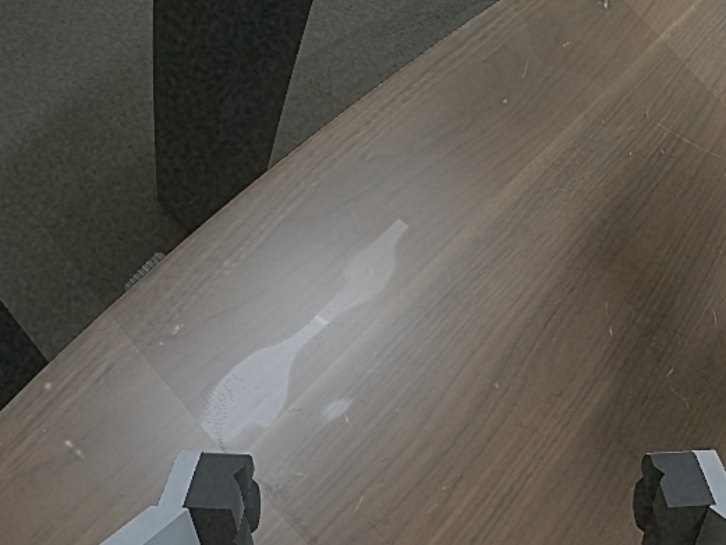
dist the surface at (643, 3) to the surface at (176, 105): 0.647 meters
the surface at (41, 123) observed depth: 1.323 meters
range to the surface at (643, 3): 0.573 meters
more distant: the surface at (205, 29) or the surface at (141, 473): the surface at (205, 29)
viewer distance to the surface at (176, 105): 0.965 meters
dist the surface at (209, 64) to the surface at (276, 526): 0.625 meters
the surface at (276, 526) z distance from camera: 0.350 meters
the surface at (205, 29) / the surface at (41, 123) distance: 0.728 meters
